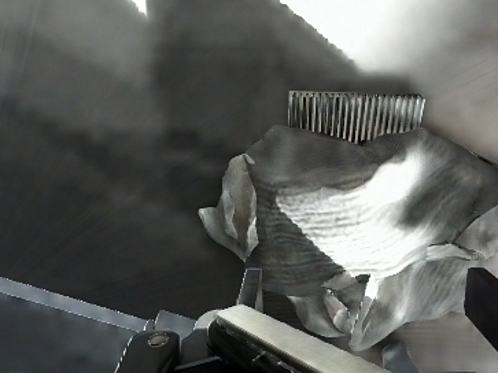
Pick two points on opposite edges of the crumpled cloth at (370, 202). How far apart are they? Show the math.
Actual size: about 14.5 cm
Edges: (297, 316), (420, 127)
Apparent size = sqrt((420 - 297)^2 + (316 - 127)^2) = 225 px
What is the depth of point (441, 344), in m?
0.340
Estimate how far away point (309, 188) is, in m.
0.180
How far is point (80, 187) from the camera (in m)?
0.252
